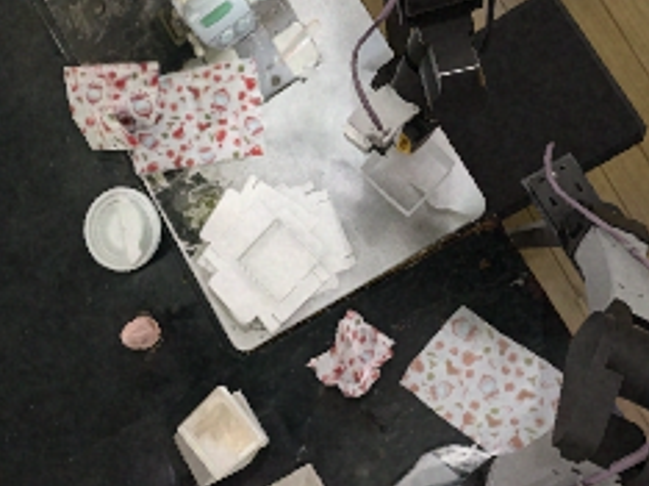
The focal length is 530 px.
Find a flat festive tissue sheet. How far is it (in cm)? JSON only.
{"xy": [520, 401], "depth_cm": 82.9}
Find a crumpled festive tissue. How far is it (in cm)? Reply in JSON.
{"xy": [348, 367], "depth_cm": 88.8}
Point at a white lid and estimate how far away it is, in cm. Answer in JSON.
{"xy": [117, 212], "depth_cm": 98.0}
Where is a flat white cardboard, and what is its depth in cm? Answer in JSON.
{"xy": [248, 290], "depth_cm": 89.3}
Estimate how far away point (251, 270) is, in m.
0.891
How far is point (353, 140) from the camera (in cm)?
62.1
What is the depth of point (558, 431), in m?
0.433
